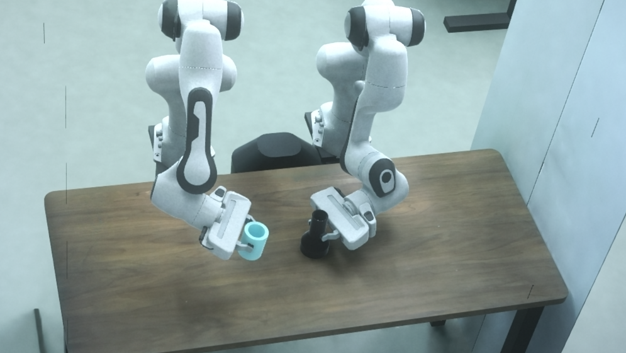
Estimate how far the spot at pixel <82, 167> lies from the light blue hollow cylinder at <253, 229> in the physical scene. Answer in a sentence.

It comes to 1.52 m.

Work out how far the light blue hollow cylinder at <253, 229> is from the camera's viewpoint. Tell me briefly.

Looks like 3.26 m.

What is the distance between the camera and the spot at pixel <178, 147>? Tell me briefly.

Close to 3.70 m.

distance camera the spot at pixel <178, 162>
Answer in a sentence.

It's about 3.22 m away.

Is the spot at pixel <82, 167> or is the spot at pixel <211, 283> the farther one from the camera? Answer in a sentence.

I'd go with the spot at pixel <82, 167>.

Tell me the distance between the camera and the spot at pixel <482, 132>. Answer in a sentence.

The camera is 3.99 m from the spot at pixel <482, 132>.

